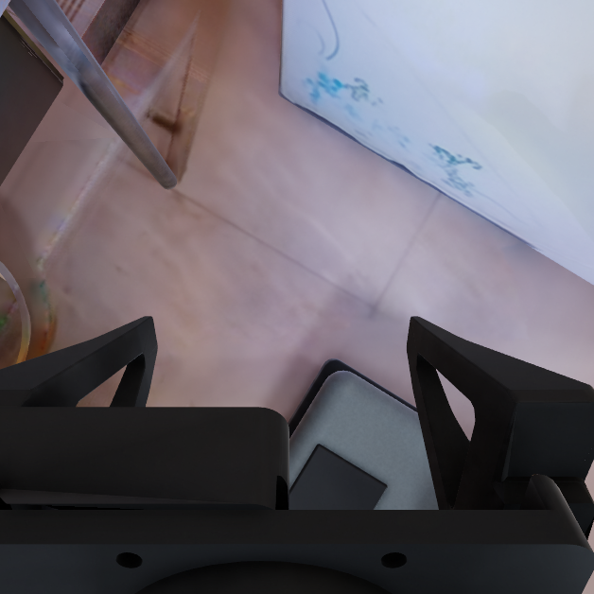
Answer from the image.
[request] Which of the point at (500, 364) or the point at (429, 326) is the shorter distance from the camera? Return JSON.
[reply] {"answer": "point at (500, 364)"}
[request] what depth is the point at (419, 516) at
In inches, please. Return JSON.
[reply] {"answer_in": 3.1}
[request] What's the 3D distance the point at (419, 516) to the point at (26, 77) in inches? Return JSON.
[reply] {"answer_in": 23.7}
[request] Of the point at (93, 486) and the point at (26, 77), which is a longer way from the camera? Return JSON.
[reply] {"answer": "point at (26, 77)"}
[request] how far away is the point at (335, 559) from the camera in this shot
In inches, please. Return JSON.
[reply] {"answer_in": 3.0}
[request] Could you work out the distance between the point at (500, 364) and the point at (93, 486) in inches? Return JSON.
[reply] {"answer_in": 3.5}
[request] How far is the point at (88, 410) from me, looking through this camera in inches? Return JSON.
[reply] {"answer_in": 3.8}
